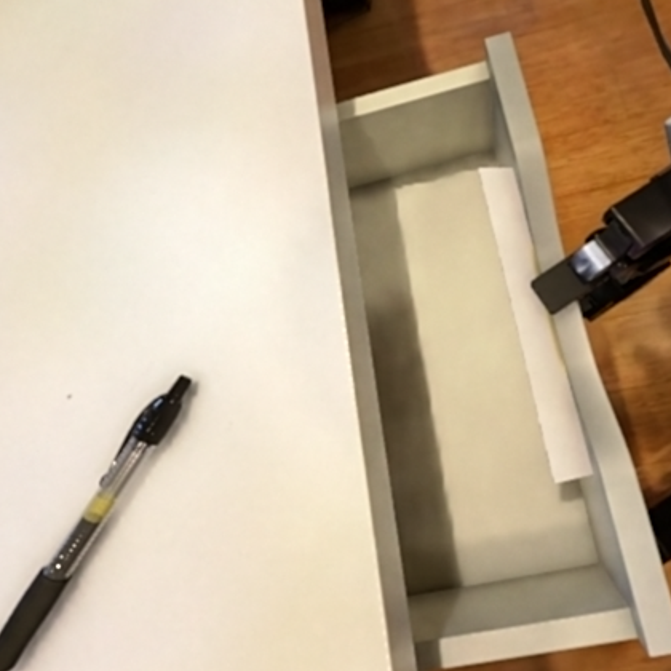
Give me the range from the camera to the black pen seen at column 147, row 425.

about 0.210 m

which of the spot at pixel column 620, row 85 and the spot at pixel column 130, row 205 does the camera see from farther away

the spot at pixel column 620, row 85

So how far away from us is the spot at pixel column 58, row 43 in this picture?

about 0.296 m

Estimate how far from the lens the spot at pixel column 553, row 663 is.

about 0.733 m

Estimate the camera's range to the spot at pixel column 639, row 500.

about 0.184 m

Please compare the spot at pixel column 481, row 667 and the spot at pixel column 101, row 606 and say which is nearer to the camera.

the spot at pixel column 101, row 606

